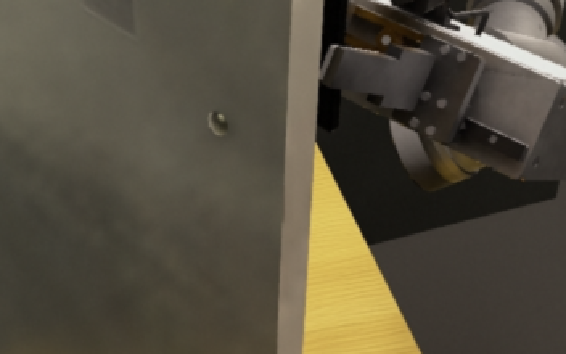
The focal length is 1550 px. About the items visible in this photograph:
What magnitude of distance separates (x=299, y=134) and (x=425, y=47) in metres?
0.101

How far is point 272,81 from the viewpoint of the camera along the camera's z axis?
0.550 m

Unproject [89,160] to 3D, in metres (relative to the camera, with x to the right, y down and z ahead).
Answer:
(-0.086, -0.008, 0.686)

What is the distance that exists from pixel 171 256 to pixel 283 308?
70 mm

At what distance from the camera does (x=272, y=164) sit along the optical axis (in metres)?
0.575

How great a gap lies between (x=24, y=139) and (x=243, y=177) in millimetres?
172

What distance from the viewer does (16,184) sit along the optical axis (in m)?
0.757

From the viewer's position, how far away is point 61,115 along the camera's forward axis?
27.02 inches

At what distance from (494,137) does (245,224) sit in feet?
0.363

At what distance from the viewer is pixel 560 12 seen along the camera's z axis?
3.228 feet

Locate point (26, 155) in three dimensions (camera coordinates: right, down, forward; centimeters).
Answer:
(-12.3, -1.0, 73.4)

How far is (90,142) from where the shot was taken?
2.221ft

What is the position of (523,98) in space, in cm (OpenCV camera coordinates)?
(9.8, -3.2, 63.7)

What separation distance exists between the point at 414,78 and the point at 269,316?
0.113 metres

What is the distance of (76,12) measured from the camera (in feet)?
2.081

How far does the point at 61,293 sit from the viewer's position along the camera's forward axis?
77.5 cm

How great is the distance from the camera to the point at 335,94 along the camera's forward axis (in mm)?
606
